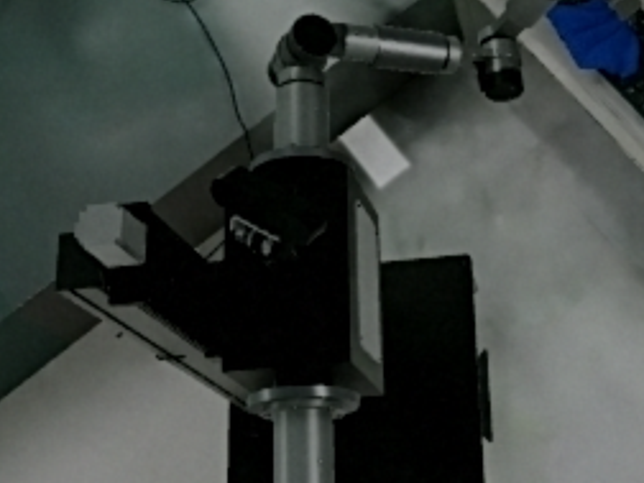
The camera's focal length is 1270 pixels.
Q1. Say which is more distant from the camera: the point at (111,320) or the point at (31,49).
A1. The point at (31,49).

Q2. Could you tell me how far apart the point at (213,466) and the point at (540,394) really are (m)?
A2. Approximately 0.74 meters.

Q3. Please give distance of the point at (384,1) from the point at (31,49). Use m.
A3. Approximately 0.83 meters.

